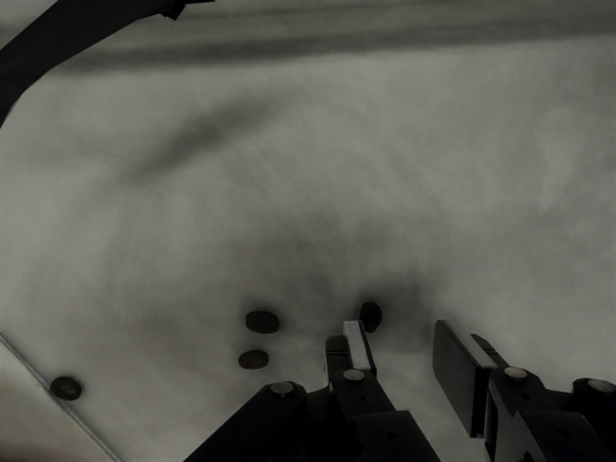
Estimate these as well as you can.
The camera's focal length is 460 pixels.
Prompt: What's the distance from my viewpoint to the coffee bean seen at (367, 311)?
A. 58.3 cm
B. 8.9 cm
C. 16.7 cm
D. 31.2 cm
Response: C.

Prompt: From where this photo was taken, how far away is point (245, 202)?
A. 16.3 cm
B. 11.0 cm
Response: A.

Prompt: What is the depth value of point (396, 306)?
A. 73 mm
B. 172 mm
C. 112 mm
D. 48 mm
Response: B.

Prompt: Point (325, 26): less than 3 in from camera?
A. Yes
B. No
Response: B.

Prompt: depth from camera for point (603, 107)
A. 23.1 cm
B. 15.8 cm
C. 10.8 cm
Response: B.

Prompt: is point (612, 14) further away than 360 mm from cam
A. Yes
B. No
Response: B.

